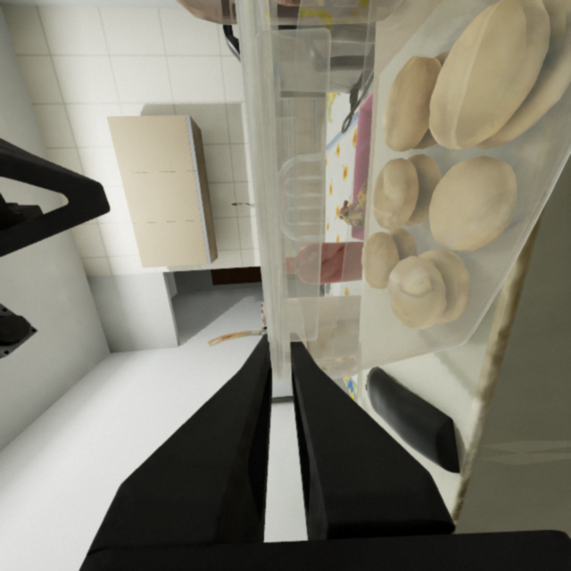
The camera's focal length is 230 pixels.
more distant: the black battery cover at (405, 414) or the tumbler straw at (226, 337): The tumbler straw.
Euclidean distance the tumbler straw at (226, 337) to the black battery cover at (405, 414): 10.5 in.
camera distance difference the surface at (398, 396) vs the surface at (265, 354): 3.6 in.
